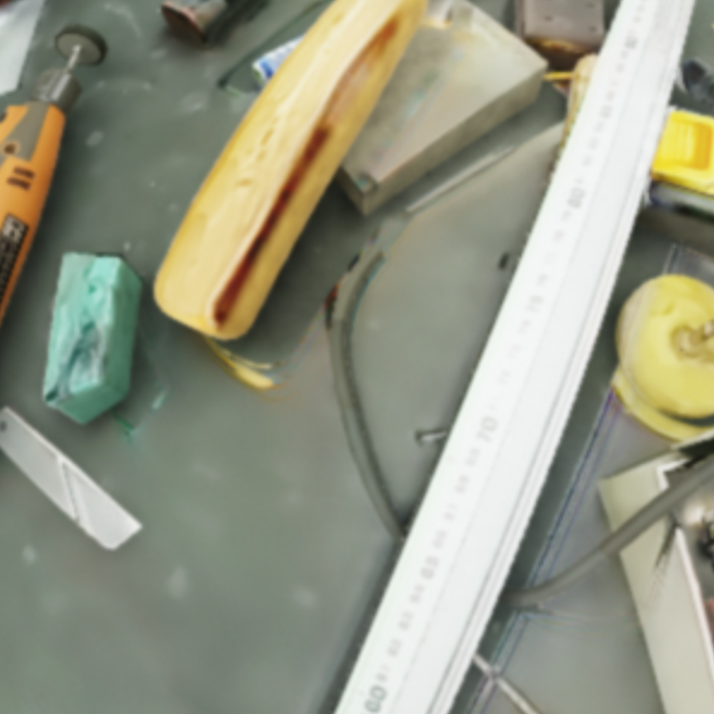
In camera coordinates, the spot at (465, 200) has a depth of 0.256 metres.
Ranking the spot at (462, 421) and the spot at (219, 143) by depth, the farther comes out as the spot at (219, 143).
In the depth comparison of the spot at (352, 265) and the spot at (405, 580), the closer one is the spot at (405, 580).
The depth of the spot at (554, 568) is 0.212 metres.
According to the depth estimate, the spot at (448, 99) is 0.243 metres from the camera.
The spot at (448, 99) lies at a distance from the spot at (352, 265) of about 0.082 metres.
